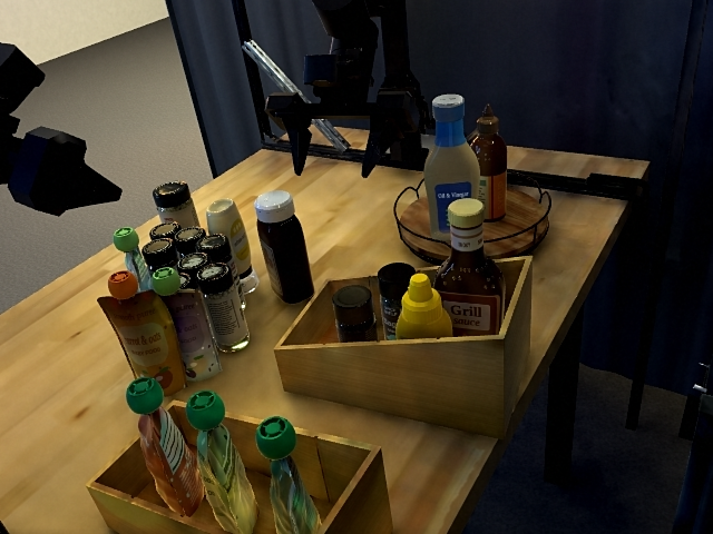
Q: What's the distance to the orange capped baby food pouch seen at 148,327 from the camera position?
A: Approximately 73.9 cm.
Q: What's the distance to pixel 389,22 from the camera position?
A: Approximately 107.5 cm.
Q: What's the distance to pixel 330,135 from the camera position?
A: Approximately 129.0 cm.
Q: What's the distance to pixel 587,203 from the camera position?
A: Approximately 105.3 cm.
Q: What's the distance to pixel 547,272 from the camera position?
A: Approximately 90.8 cm.
